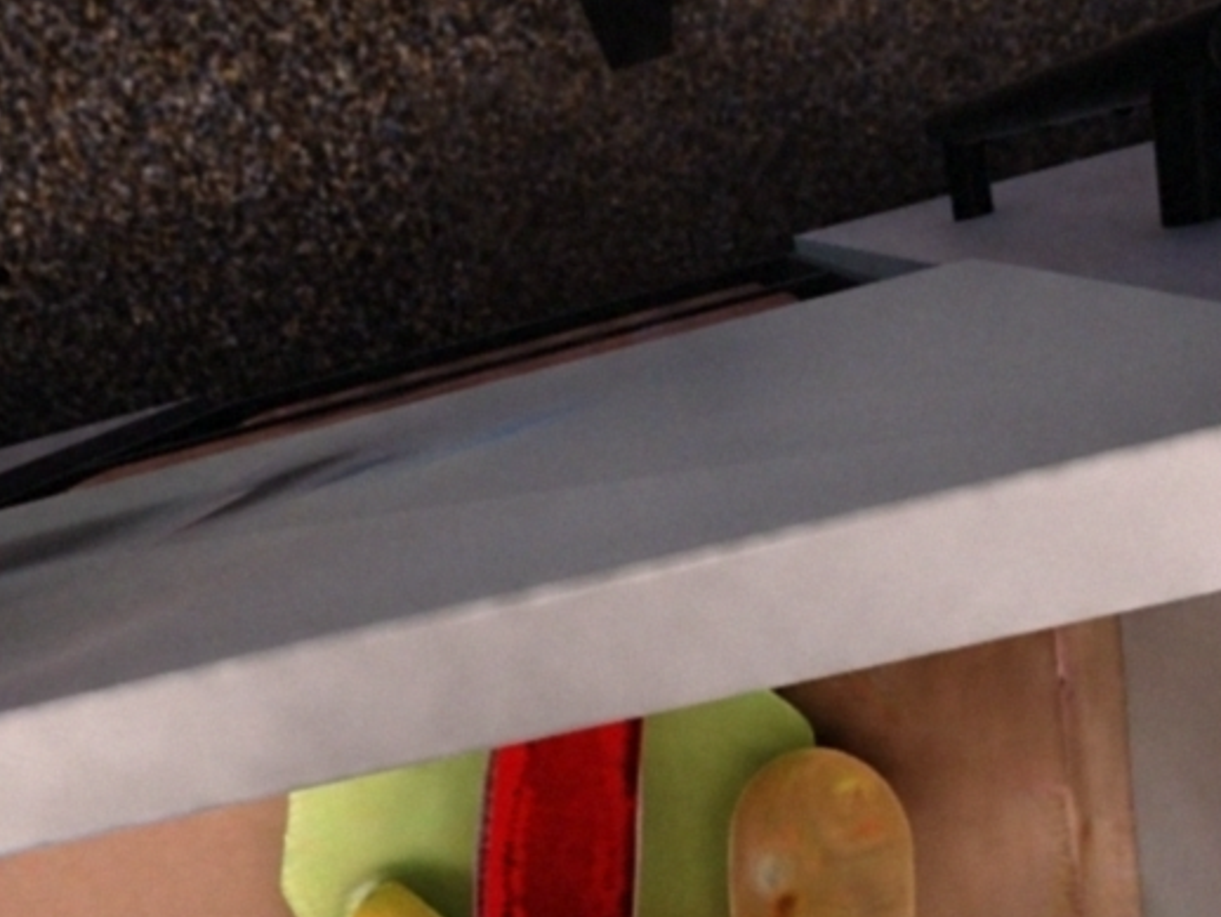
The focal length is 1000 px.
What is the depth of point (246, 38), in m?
0.535
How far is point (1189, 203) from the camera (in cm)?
19.3
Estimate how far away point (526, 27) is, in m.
0.531
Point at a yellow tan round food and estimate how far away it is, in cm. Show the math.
Location: (847, 840)
Endpoints: (728, 879), (914, 879)
Size in pixels = 914 − 728 = 186 px
Actual size ≈ 2.8 cm
Distance from the camera = focal length × actual size / size in pixels = 1000 × 2.8 / 186 = 15.1 cm
